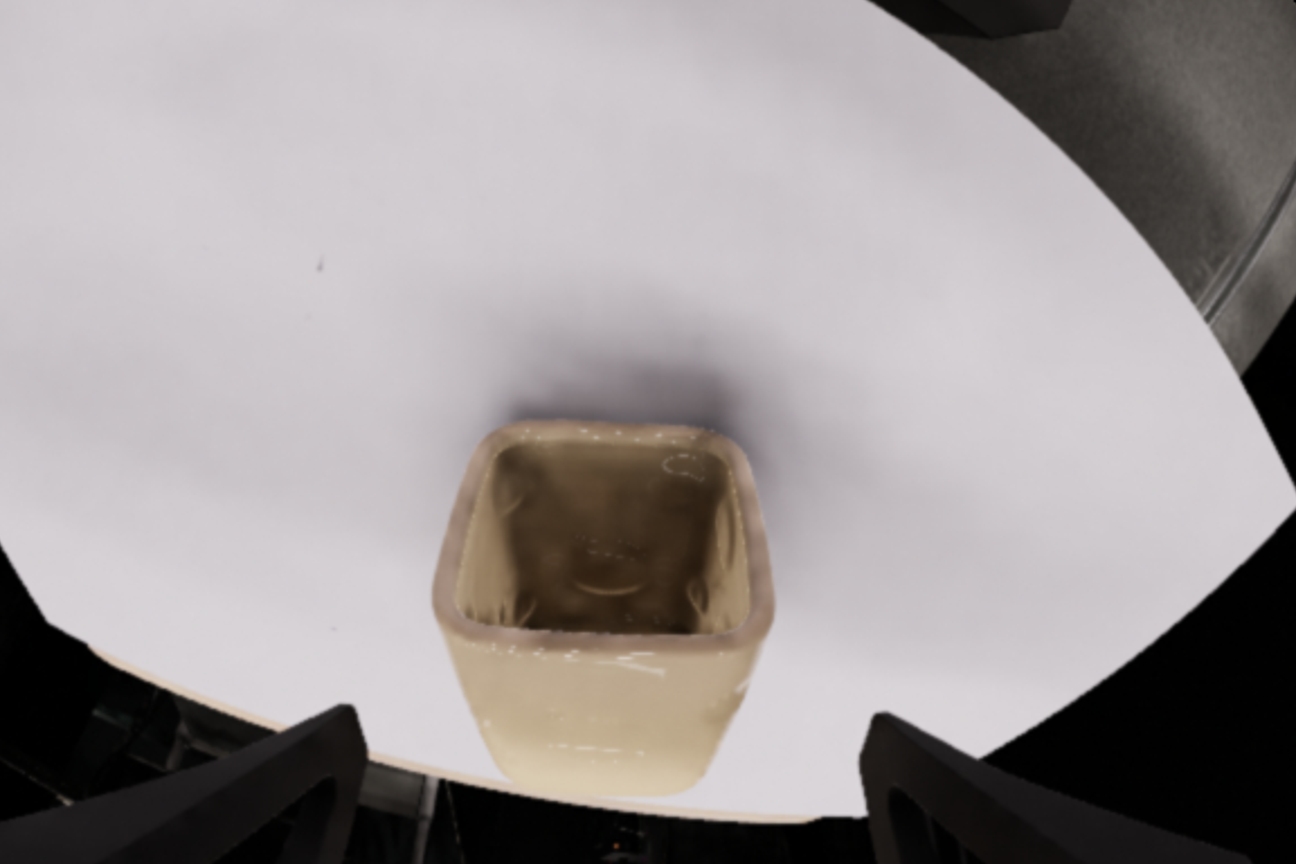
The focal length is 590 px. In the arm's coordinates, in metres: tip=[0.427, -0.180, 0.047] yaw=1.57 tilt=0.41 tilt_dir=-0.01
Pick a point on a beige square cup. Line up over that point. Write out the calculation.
Beige square cup: at (628, 595)
Going straight down, the gripper lands at: (620, 406)
Error right in the image ~ 0.003 m
Error up in the image ~ -0.090 m
Image right, in the arm's axes = (cos(yaw), sin(yaw)) = (cos(1.57), sin(1.57)) = (0.001, 1.000)
Image up, in the arm's axes = (-sin(yaw), cos(yaw)) = (-1.000, 0.001)
Move = error right * image right + error up * image up = 0.003 * (0.001, 1.000) + (-0.090) * (-1.000, 0.001) = (0.090, 0.003) m
New position = tip + move = (0.427, -0.180) + (0.090, 0.003) = (0.517, -0.177) m
Length of the move = sqrt(0.090**2 + 0.003**2) = 0.090 m
Lined up to begin with (within 0.02 m)? 0.090 >= 0.02, so no
